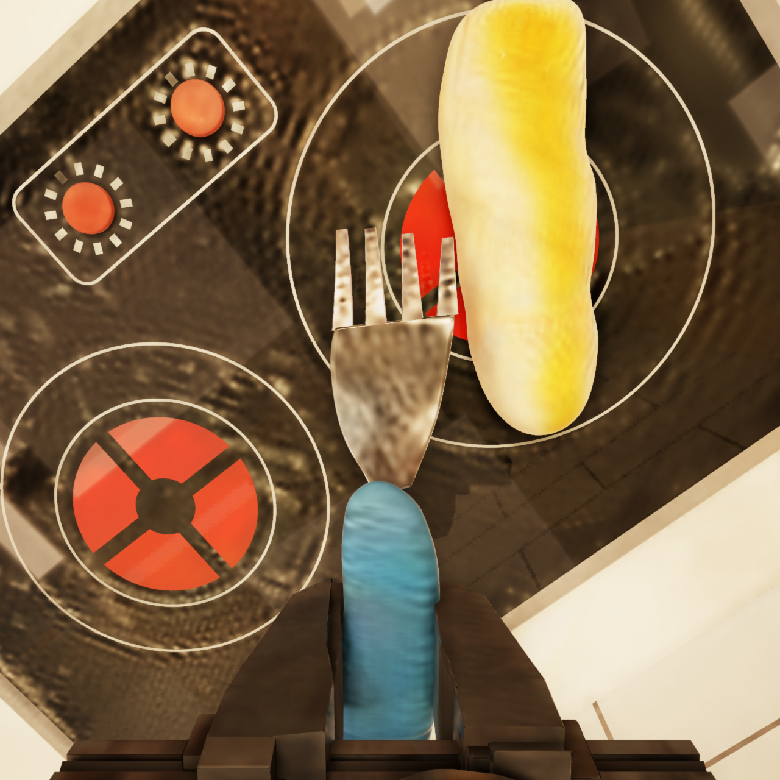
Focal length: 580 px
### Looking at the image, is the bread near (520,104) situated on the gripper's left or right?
Right

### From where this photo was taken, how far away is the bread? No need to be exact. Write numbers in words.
Twelve centimetres

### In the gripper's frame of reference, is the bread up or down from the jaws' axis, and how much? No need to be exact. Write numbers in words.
Up eleven centimetres

